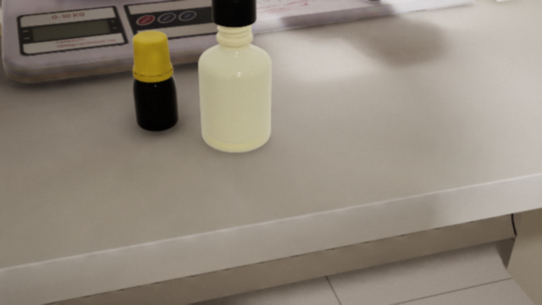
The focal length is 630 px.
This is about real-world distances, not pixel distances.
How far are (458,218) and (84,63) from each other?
0.256 metres

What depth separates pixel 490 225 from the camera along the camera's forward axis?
139.1 cm

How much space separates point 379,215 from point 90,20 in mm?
263

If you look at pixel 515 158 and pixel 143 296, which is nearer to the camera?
pixel 515 158

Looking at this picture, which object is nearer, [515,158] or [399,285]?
[515,158]

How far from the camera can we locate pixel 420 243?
53.33 inches

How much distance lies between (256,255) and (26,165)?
135mm

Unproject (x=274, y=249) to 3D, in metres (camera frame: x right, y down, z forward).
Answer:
(0.002, 0.048, 0.314)

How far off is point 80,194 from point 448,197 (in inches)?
7.46

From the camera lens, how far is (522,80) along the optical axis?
0.438m

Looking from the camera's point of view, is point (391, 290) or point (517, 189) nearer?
point (517, 189)

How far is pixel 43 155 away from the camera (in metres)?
0.349

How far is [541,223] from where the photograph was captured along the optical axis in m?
1.208

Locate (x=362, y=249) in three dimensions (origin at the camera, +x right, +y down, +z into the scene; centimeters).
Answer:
(18.9, 20.1, 131.2)

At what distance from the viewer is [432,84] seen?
430 mm

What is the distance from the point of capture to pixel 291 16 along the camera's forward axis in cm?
50.6

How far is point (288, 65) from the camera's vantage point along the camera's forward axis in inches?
17.77
